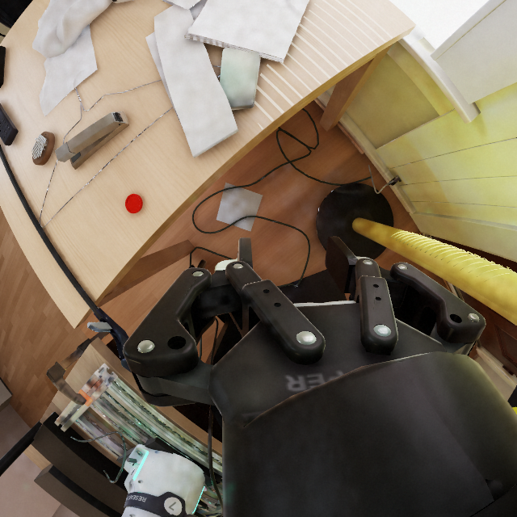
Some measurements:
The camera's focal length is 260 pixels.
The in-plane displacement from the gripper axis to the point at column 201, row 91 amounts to 0.08 meters left and 0.14 meters up.
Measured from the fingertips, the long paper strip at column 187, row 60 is 0.35 meters away.
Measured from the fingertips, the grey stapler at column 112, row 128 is 0.37 meters away.
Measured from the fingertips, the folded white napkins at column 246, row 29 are 0.37 meters away.
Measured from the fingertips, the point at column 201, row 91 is 0.29 meters away.
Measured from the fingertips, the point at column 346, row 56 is 0.35 meters away.
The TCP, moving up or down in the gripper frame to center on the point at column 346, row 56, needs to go 0.21 meters up.
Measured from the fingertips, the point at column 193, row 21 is 0.43 meters away.
